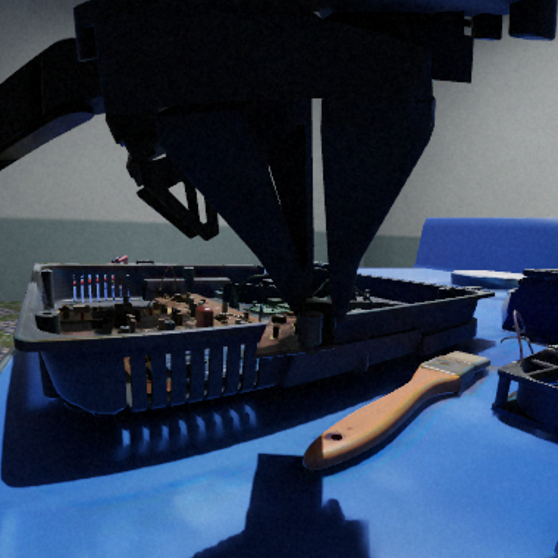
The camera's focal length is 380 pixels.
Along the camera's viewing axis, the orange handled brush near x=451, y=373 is 0.203 metres out.
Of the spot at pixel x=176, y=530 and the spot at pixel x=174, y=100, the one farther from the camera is the spot at pixel x=176, y=530.
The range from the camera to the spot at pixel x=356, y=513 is 0.106 metres.
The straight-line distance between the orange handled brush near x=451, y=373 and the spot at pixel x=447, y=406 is 0.025 metres.
